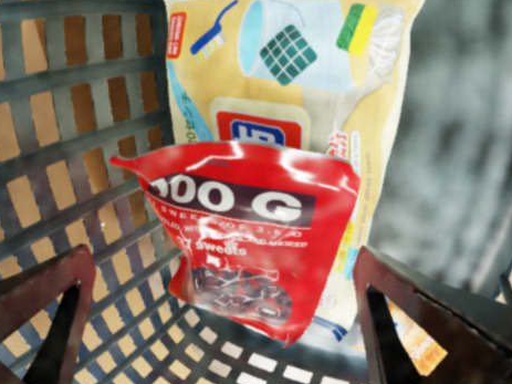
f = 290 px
- Under 100 mm from my fingertips to the grey plastic basket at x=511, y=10? Answer yes or no.
- no
- How much farther forward along the gripper's axis is the red snack bag at x=281, y=218 than the fingertips (mm)?
- 21 mm
- Hey, is the hand aimed at the red snack bag at x=281, y=218 to within about 10 mm? Answer yes or no.
- no
- How far should the hand move laterally to line up with point x=128, y=44 (mm)?
- left by 55 mm
- How should the TCP move vertically in its camera image, up or down, to point straight at point x=128, y=44?
- up
